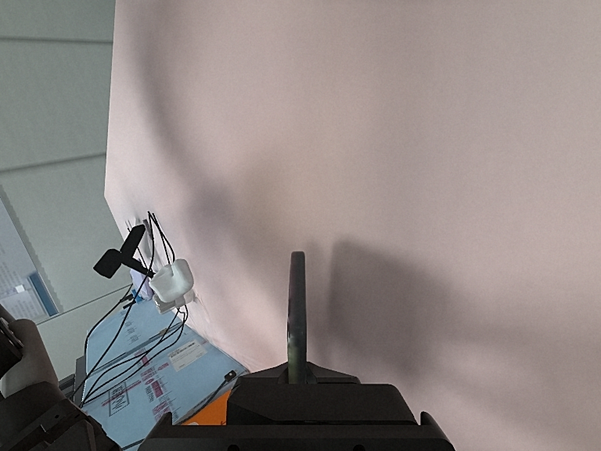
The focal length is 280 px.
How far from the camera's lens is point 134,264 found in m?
0.795

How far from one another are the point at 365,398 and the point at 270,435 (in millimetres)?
40

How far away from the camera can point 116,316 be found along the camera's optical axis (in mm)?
1198

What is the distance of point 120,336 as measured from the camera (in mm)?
972

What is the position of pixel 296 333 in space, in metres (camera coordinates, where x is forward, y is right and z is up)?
(0.138, -0.002, -0.054)

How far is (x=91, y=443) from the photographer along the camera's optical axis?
0.203m

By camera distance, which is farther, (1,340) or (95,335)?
(95,335)

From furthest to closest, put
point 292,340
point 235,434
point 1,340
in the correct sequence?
point 1,340 > point 292,340 > point 235,434

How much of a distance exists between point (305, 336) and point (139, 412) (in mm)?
552

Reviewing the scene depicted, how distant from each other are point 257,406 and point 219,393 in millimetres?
457

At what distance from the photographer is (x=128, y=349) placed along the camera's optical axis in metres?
0.847

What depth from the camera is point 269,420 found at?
10.1 cm

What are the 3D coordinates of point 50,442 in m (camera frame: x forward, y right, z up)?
(0.226, -0.205, -0.178)

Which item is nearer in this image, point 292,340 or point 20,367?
point 292,340

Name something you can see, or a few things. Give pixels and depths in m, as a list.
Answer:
- smartphone [293,340]: 0.138 m

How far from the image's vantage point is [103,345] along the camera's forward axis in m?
0.943

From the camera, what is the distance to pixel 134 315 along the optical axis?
1.128 m

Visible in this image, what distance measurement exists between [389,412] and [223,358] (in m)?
0.575
